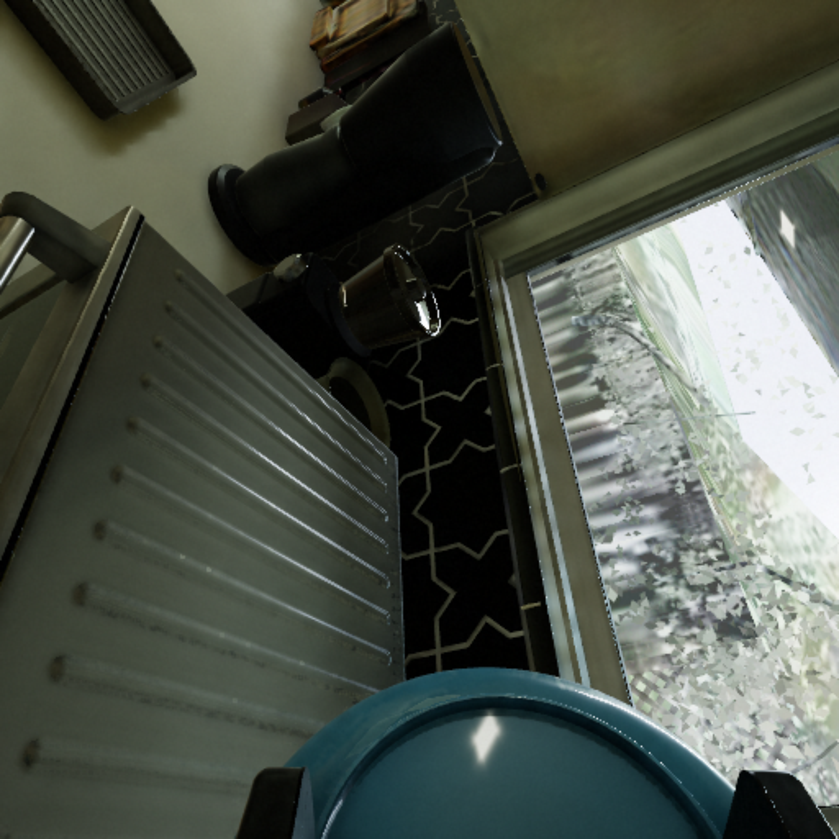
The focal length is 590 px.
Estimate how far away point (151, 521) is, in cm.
28.3
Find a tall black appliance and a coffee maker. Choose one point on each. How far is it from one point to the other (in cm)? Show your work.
Tall black appliance: pixel (300, 167), depth ≈ 86.0 cm
Coffee maker: pixel (405, 130), depth ≈ 78.9 cm
Difference in the image plane ≈ 15.5 cm
Depth difference = 86.0 − 78.9 = 7.1 cm
Total distance = √(difference in the image plane² + depth difference²) = √(15.5² + 7.1²) = 17.0 cm
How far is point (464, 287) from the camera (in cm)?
86.6
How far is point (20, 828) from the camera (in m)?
0.195
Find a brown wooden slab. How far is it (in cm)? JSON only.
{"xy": [358, 23], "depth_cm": 152.6}
